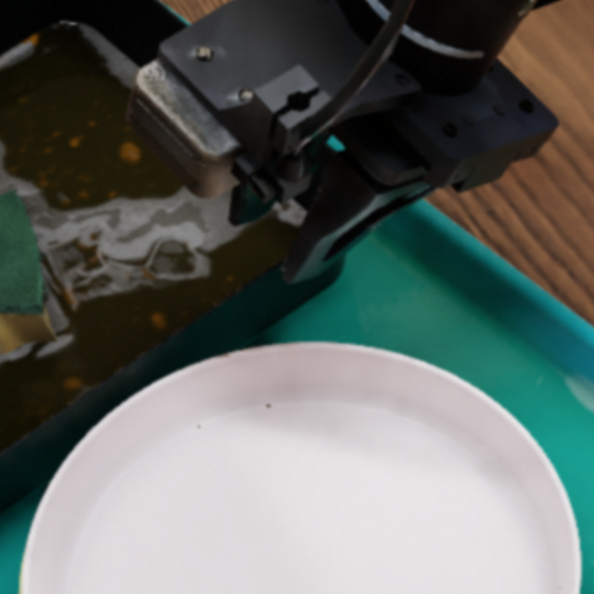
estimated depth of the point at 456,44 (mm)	999
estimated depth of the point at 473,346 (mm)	1133
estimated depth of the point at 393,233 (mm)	1163
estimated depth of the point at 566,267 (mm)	1159
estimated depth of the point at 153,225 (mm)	1166
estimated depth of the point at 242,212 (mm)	1079
